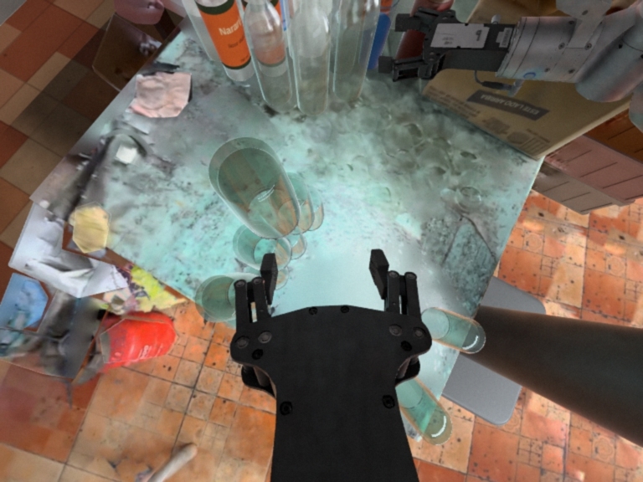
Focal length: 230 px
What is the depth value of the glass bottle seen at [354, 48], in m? 0.422 m.
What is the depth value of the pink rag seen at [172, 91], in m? 0.540 m.
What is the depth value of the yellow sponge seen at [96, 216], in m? 0.467 m.
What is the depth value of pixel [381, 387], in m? 0.086 m.
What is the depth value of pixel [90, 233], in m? 0.460 m.
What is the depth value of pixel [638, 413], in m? 0.295 m.
